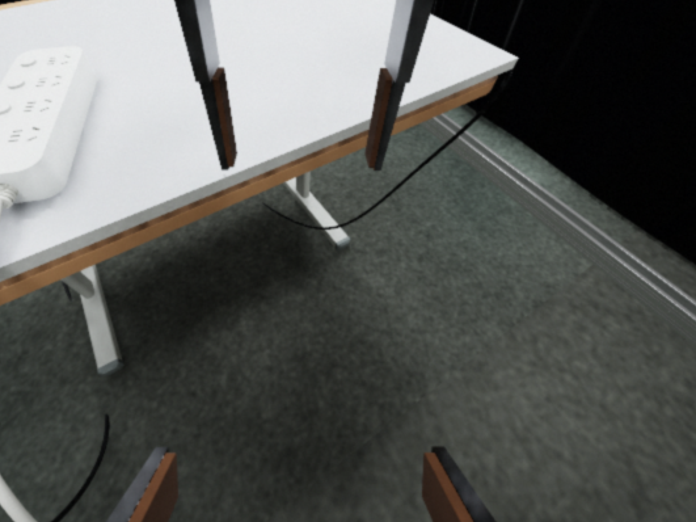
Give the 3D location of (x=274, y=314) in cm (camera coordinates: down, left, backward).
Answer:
(14.4, 22.3, -86.7)

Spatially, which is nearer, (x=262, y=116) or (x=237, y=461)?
(x=262, y=116)

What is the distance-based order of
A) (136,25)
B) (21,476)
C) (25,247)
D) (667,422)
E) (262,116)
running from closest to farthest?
1. (25,247)
2. (262,116)
3. (136,25)
4. (21,476)
5. (667,422)

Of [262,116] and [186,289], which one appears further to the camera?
[186,289]

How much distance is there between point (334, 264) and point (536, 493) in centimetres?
67.9

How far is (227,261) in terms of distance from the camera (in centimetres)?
92.5

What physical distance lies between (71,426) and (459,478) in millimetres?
934

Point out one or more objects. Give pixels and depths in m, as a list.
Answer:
- white power strip [25, 110]: 0.223 m

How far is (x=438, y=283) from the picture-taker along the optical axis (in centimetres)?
100.0

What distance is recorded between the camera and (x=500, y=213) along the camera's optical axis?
118.6cm

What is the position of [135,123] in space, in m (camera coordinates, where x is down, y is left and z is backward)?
(-0.141, 0.220, -0.277)

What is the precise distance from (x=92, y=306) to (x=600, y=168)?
1660mm

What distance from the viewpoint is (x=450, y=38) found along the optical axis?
0.431m

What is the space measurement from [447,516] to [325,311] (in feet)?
2.682

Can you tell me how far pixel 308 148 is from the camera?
294 millimetres

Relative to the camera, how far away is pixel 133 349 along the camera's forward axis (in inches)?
29.63

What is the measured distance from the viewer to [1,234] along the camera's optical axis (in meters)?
0.196

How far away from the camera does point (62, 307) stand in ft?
2.522
